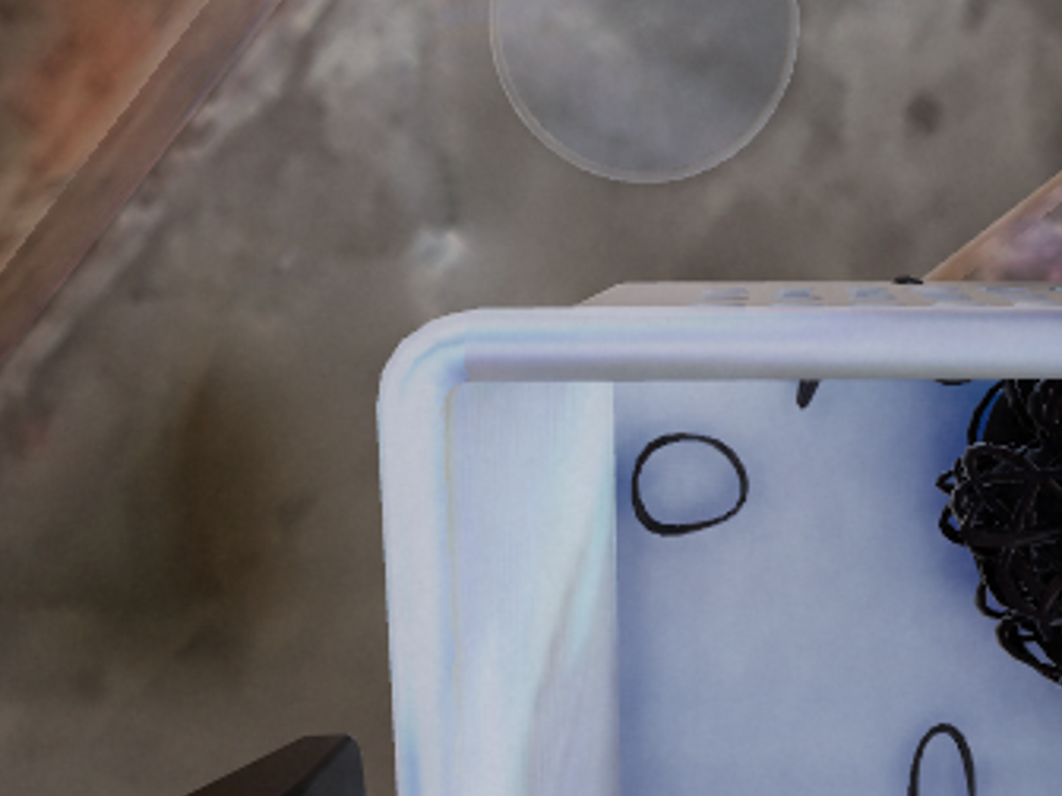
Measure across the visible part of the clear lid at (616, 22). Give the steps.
Real size ≈ 8.1 cm
Endpoints: (489, 22), (798, 22)
Size in the image = 798 - 489 = 309 px
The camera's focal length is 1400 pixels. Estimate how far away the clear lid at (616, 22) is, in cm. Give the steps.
Depth = focal length × real size / size in the image = 1400 × 8.1 / 309 = 36.7 cm
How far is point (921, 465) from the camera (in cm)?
23.5
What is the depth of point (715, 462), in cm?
23.5
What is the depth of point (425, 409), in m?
0.122
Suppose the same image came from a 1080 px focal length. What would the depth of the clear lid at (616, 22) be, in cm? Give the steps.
Depth = focal length × real size / size in the image = 1080 × 8.1 / 309 = 28.3 cm
